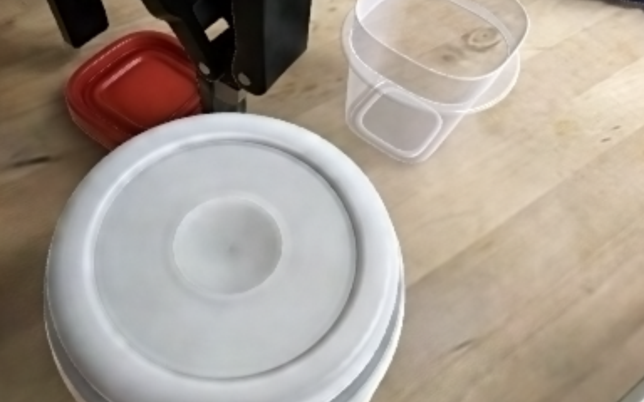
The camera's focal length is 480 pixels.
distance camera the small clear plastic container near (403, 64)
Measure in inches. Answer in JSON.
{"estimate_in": 7.1}

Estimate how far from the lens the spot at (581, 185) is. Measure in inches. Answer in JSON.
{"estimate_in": 9.6}

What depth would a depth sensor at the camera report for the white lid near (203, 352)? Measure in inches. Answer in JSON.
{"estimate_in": 3.9}

